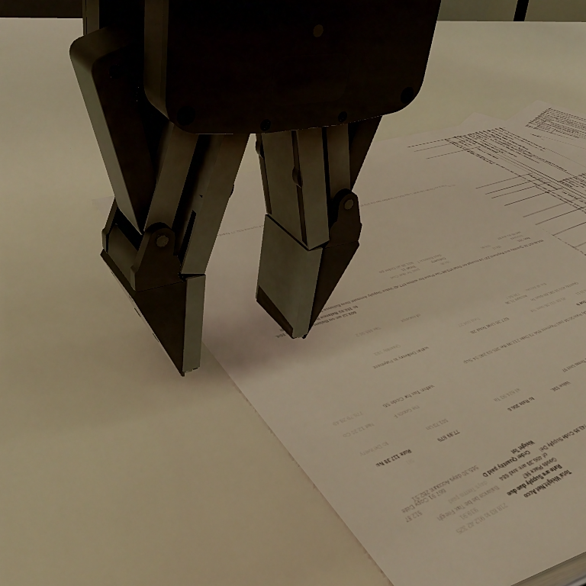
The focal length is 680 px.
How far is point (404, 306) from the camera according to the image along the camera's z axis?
30.2cm

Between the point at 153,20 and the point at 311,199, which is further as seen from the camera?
the point at 311,199

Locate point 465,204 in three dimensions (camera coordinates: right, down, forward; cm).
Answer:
(9.9, -5.0, 38.8)

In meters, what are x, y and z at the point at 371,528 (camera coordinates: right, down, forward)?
(0.023, 0.071, 0.205)

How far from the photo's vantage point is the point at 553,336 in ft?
0.969

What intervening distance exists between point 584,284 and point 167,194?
23.0 centimetres

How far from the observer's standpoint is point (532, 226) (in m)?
0.375

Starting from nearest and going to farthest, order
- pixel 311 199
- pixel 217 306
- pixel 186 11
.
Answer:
pixel 186 11 → pixel 311 199 → pixel 217 306

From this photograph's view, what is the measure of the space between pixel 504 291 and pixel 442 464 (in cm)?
11.9

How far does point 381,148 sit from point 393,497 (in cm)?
27.9

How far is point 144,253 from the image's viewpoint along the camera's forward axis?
0.188m

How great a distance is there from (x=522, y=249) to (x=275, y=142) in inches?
7.55

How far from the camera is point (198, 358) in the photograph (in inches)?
8.69

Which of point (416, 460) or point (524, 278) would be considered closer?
point (416, 460)

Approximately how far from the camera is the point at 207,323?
27.7 centimetres

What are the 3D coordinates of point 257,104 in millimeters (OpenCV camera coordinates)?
(-9, -46, 165)

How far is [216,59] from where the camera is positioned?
0.153 metres

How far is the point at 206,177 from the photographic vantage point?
7.38 inches

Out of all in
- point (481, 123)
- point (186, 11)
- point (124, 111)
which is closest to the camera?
point (186, 11)

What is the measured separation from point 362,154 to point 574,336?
14.2 cm

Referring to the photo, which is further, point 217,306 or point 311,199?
point 217,306

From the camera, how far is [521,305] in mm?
312

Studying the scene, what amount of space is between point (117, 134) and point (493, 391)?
17.1 cm
